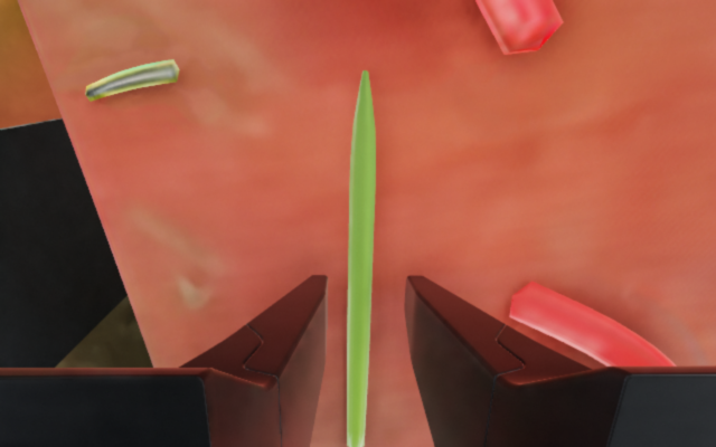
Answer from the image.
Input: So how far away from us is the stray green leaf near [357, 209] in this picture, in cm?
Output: About 10.7 cm from the camera.
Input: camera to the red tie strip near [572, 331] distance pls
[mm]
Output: Around 117 mm.
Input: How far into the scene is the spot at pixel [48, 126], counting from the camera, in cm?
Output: The depth is 28.9 cm.
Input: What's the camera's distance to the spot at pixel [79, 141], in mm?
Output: Estimated at 102 mm.
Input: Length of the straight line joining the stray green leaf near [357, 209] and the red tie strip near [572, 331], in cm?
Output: Best guess: 6.7 cm.
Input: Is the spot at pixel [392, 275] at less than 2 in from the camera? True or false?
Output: false
